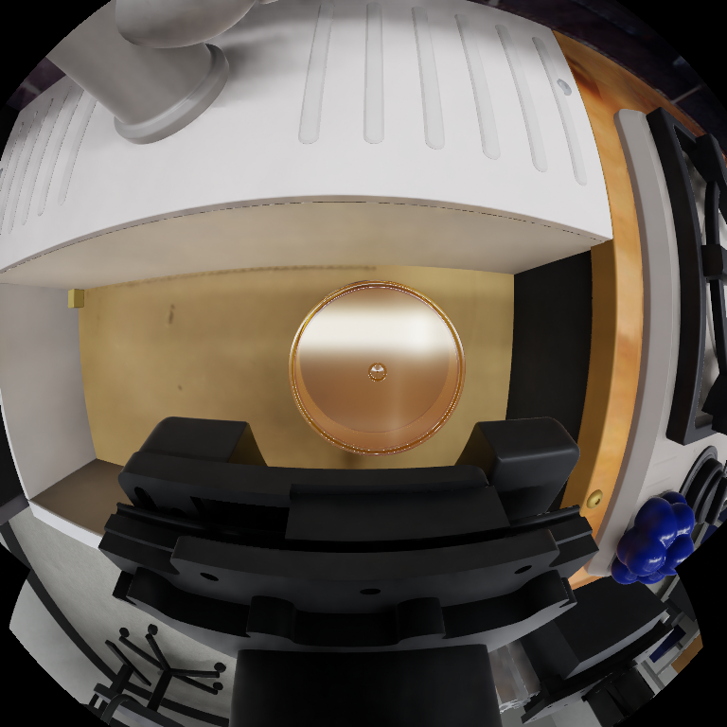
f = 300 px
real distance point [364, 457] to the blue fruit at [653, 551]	17 cm.
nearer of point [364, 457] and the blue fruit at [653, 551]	The blue fruit at [653, 551].
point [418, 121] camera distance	7 cm.
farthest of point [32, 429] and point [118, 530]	Point [32, 429].
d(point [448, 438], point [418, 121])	17 cm.
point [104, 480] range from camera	16 cm.
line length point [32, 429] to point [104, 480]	7 cm.
